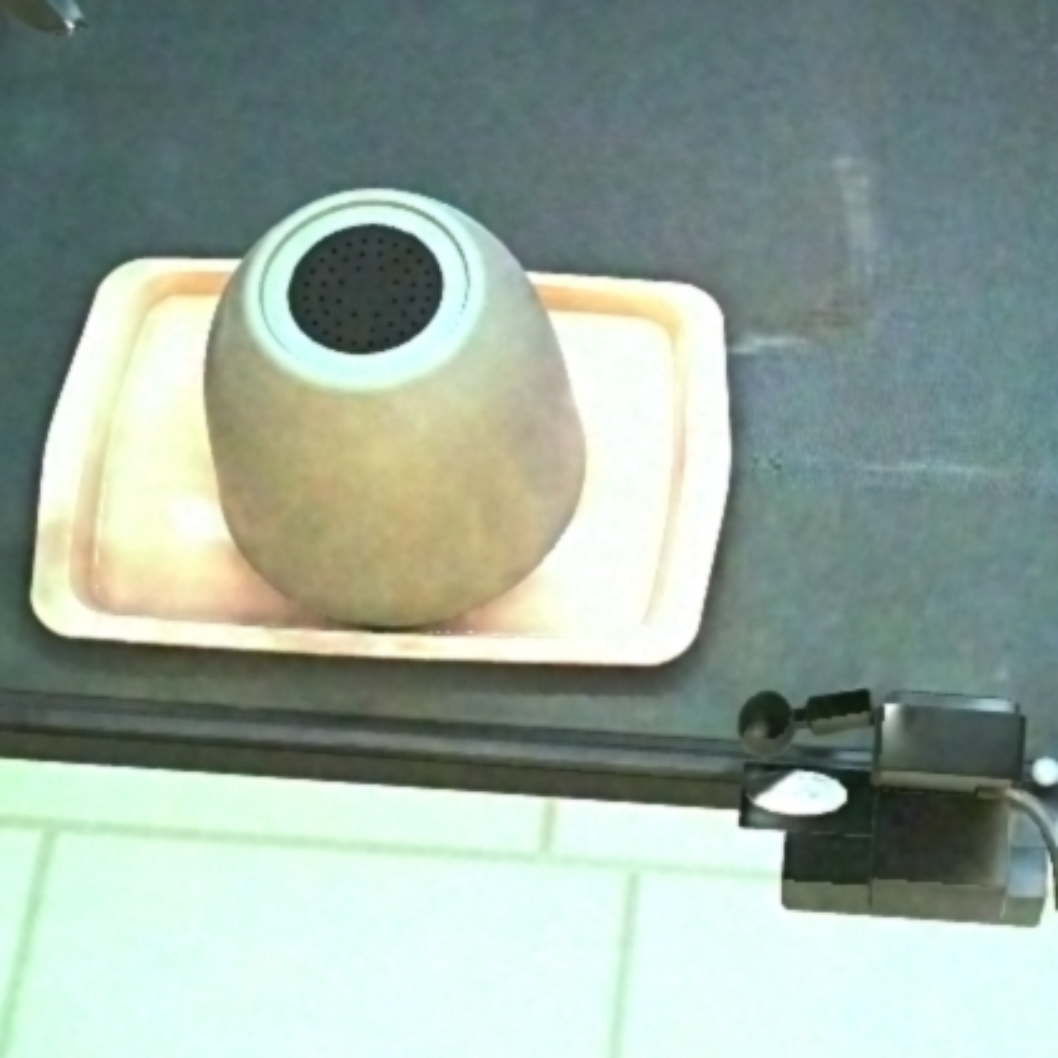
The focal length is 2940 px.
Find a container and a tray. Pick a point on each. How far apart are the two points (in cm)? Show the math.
Container: pixel (393, 491), depth ~ 91.0 cm
Tray: pixel (139, 581), depth ~ 97.6 cm
Difference in the image plane ~ 10.1 cm
Depth difference = 97.6 - 91.0 = 6.6 cm
Straight-line distance = sqrt(difference in the image plane**2 + depth difference**2) = sqrt(10.1**2 + 6.6**2) = 12.1 cm
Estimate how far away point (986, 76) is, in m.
1.103
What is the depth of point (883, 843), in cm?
92.5
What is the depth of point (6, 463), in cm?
100.1
